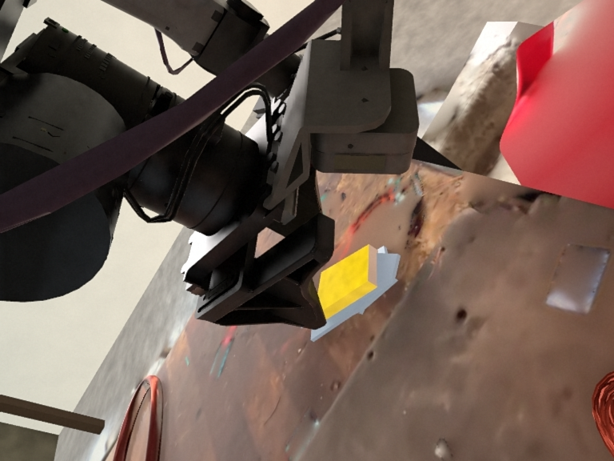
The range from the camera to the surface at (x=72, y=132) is 14.4 centimetres.
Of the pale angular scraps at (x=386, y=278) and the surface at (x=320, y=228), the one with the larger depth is the pale angular scraps at (x=386, y=278).
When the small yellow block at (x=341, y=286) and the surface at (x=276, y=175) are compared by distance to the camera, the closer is the surface at (x=276, y=175).
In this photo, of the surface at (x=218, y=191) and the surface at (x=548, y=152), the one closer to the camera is the surface at (x=218, y=191).
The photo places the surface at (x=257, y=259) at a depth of 24.2 centimetres.
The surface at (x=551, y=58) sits 76.0 centimetres from the camera.
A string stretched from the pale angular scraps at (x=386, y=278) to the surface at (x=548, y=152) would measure 50.7 centimetres.
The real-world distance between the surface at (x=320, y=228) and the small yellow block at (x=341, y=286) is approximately 12.3 centimetres.
